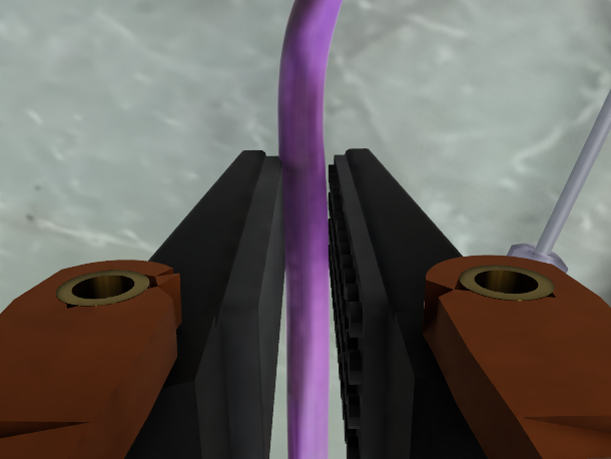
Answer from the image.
### Estimate the distance from the camera to the purple toothbrush at (310, 406). (in centimetres) A rough figure will do. Return JSON.
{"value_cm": 12}

### What's the camera depth reading for the translucent purplish handled screwdriver at (598, 129), in centimetres? A rough figure will do. Return JSON.
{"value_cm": 14}

### Camera distance of point (30, 418), in centimetres? A rough figure will do. Return JSON.
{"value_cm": 3}

### Point (203, 407) is how far from the camera, in centimetres? A rough figure will do. Return JSON.
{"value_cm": 4}

